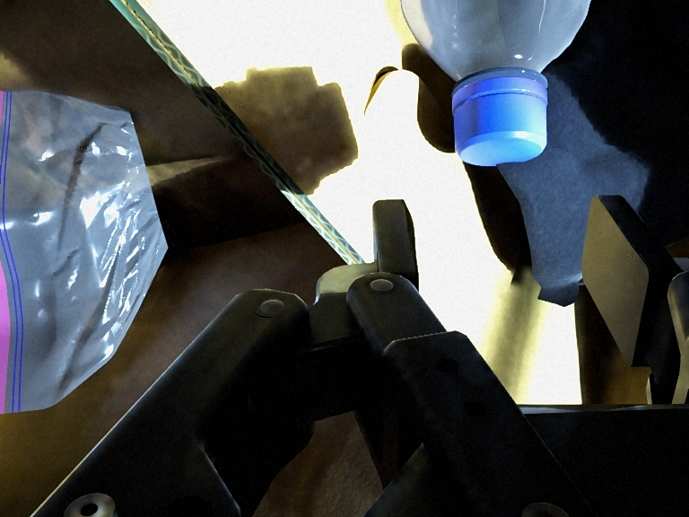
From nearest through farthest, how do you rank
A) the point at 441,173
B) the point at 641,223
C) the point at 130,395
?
the point at 641,223, the point at 441,173, the point at 130,395

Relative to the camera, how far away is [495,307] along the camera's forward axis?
28.6 cm

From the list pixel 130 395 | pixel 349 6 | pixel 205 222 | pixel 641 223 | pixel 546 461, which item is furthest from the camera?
pixel 205 222

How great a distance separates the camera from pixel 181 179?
633 millimetres

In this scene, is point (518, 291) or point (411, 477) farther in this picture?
point (518, 291)

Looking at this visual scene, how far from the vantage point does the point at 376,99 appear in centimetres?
23.6

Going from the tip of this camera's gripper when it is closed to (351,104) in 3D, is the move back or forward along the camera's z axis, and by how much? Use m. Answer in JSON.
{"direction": "forward", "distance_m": 0.060}

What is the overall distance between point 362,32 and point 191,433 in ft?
0.591

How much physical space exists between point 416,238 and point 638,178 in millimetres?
84

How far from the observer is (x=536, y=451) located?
0.262 ft

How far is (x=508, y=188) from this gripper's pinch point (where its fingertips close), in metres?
0.151

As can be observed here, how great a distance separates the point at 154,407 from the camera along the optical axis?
0.095 meters

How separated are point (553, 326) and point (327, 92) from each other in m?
0.169

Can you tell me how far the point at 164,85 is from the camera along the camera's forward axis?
0.544 metres

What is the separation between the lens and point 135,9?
0.166 metres

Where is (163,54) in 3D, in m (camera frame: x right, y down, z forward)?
(-0.044, -0.050, 0.175)

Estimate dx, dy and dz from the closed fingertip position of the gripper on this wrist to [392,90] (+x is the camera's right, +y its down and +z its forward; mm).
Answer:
(-18, -51, 74)

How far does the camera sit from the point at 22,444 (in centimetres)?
62.3

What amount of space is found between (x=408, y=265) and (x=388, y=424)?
0.036m

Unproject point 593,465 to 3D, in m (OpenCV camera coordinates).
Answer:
(0.031, 0.025, 0.088)

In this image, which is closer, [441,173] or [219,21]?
[219,21]

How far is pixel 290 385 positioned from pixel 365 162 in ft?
0.411

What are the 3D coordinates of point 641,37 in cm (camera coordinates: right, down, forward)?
(10.0, -7.5, 24.1)

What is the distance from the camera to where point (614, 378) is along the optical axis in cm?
35.4

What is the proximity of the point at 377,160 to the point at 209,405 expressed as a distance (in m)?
0.152

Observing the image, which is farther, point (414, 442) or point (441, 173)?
point (441, 173)

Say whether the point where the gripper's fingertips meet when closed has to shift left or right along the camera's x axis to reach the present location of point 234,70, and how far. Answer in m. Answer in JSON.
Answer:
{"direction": "left", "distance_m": 0.063}
